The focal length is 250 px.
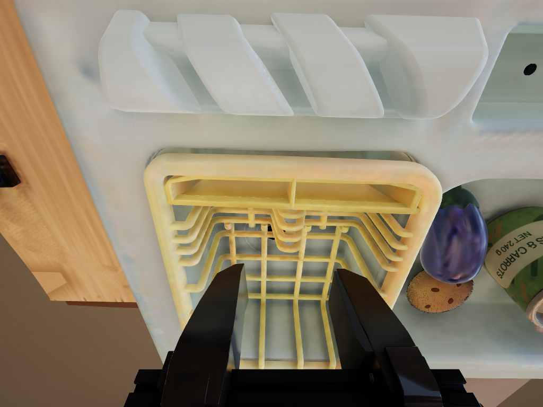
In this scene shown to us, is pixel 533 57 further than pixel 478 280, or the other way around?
pixel 478 280

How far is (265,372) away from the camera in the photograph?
0.077m

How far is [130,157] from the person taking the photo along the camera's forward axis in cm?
10.8

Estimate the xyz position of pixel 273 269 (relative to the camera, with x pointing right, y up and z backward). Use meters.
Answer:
(0.002, -0.058, -0.221)

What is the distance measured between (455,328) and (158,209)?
0.267 metres

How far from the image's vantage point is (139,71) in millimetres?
73

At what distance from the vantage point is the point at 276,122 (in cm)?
9.9

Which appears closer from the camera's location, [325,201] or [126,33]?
[126,33]

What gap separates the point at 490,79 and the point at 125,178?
0.595 ft

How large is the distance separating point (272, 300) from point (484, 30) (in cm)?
22.9

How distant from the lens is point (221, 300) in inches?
3.48

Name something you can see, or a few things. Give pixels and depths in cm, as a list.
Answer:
- yellow dish rack (335, 195): 12.7 cm

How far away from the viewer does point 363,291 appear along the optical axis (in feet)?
0.317

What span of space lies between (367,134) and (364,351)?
0.255ft

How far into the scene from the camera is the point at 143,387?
76 millimetres

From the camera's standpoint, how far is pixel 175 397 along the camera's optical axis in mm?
64

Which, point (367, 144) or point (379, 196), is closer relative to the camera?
point (367, 144)

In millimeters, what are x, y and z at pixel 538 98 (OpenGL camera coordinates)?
(137, 54, -129)
